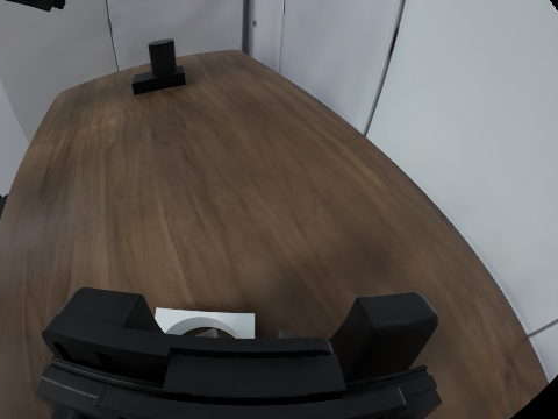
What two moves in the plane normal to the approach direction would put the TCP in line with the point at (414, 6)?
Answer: I'd say 209 mm to the right and 298 mm up.
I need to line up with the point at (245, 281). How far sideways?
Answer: Roughly 2 mm to the left.
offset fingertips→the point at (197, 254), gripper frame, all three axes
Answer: Estimate: 47 mm to the left, 9 mm up and 87 mm forward.
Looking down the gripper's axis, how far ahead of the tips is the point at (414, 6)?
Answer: Estimated 174 mm.
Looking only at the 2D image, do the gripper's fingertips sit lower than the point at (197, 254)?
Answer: Yes.
